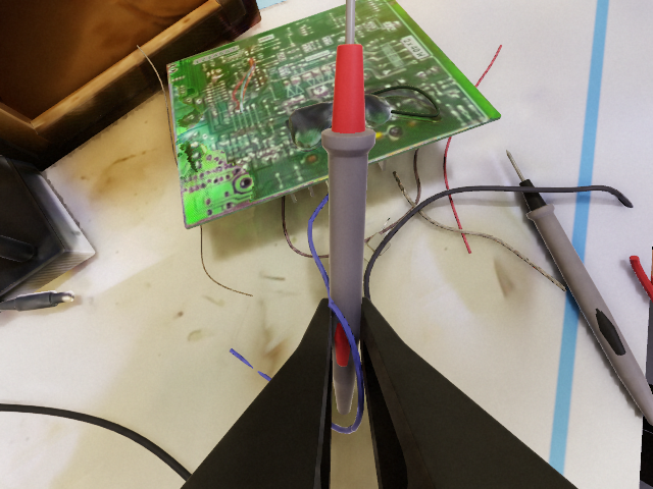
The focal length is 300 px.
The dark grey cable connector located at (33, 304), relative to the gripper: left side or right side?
Left.

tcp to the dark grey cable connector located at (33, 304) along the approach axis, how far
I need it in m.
0.042 m.

